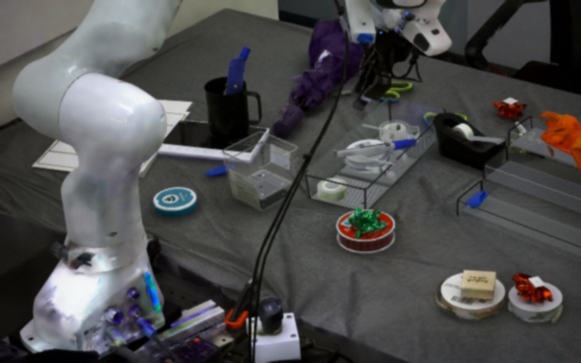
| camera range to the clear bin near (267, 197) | 2.4 metres |
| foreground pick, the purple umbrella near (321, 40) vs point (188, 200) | point (188, 200) |
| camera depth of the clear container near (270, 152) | 2.4 metres |
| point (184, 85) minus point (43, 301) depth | 0.9 metres |
